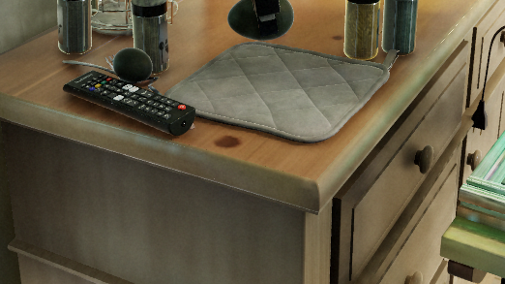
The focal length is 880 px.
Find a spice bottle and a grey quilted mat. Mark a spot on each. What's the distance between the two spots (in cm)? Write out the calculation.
Spice bottle: pixel (367, 47), depth: about 110.7 cm
Grey quilted mat: pixel (227, 95), depth: about 101.8 cm
Difference across the image: about 18.3 cm
Depth difference = 110.7 - 101.8 = 8.9 cm
Total distance = sqrt(difference across the image^2 + depth difference^2) = sqrt(18.3^2 + 8.9^2) = 20.3 cm
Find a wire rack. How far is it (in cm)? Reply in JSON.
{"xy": [119, 19], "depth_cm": 123.4}
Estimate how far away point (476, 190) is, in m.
1.013
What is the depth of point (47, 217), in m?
1.170
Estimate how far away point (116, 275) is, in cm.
113.9
